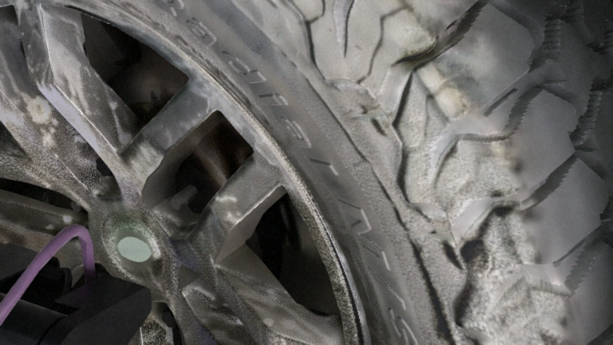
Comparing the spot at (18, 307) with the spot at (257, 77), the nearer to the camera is the spot at (18, 307).
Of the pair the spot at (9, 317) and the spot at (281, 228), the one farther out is the spot at (281, 228).
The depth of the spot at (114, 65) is 41 inches.
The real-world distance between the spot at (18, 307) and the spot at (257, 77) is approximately 8 inches.
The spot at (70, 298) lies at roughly 29 inches from the camera.
